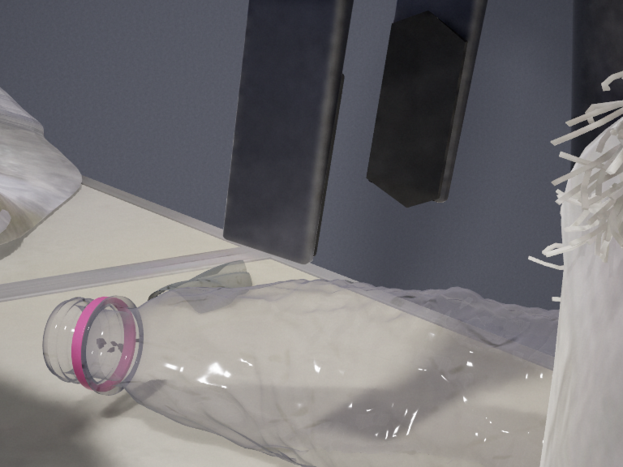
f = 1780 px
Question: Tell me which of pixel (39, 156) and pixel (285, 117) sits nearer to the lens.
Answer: The closer one is pixel (285, 117).

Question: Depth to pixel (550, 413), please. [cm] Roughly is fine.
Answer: It's 34 centimetres away.

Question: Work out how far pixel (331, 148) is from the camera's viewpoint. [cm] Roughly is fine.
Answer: The camera is 45 centimetres from pixel (331, 148).

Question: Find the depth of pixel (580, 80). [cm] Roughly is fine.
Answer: Maybe 92 centimetres.

